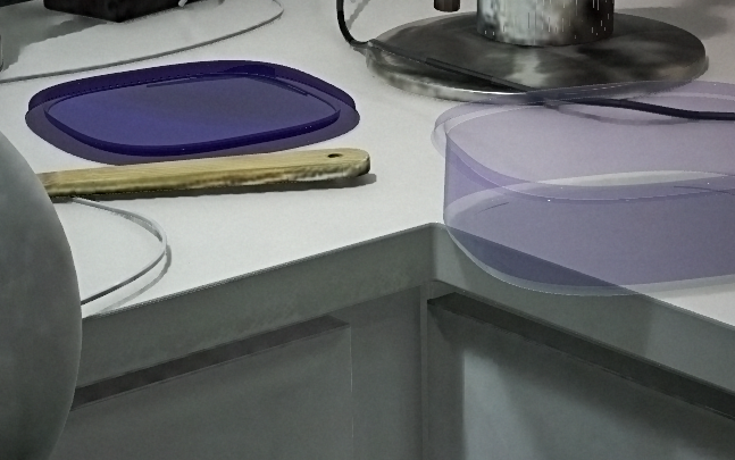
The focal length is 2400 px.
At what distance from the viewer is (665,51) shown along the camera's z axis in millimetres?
1415

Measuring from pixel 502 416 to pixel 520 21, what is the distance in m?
0.316

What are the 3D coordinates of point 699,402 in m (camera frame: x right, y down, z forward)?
(0.148, 0.077, 1.070)

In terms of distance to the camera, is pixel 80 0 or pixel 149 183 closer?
pixel 149 183

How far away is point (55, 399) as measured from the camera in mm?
489

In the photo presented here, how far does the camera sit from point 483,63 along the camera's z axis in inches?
54.74

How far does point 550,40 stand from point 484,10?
0.046 metres

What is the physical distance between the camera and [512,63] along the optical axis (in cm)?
138.7

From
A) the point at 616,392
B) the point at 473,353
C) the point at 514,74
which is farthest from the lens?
the point at 514,74

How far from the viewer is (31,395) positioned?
0.478 meters

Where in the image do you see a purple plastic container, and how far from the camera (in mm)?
[727, 219], 1055 mm

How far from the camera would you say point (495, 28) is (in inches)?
55.89

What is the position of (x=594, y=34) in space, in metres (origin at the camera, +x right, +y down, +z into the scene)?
(0.134, -0.115, 1.417)

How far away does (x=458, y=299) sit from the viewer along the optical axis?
3.951 feet

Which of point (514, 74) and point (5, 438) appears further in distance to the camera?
point (514, 74)

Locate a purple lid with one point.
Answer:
(194, 115)

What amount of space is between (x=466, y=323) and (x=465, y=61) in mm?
256

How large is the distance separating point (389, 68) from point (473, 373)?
0.910ft

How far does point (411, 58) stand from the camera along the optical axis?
1.382m
